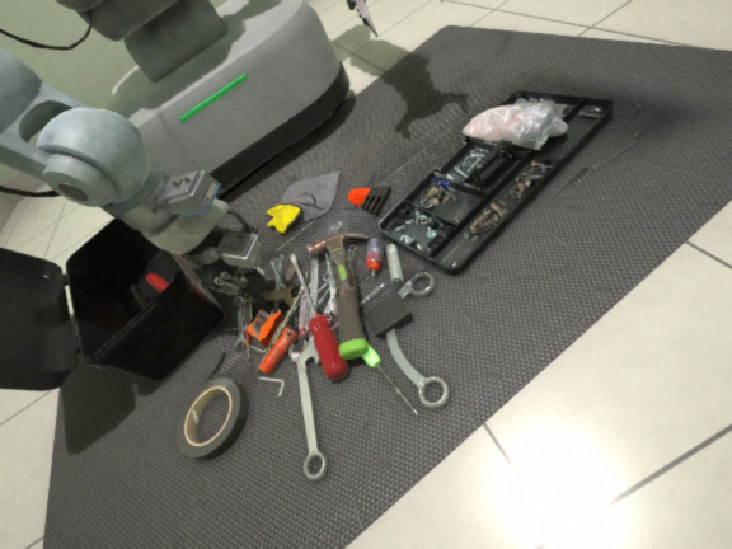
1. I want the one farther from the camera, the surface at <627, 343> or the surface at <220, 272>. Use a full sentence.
Of the pair the surface at <627, 343> and the surface at <220, 272>, the one farther out is the surface at <220, 272>.
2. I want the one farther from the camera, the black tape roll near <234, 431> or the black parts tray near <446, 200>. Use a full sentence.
Of the pair the black tape roll near <234, 431> and the black parts tray near <446, 200>, the one farther out is the black parts tray.
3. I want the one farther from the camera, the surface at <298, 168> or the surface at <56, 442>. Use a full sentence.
Of the pair the surface at <298, 168> and the surface at <56, 442>, the one farther out is the surface at <298, 168>.
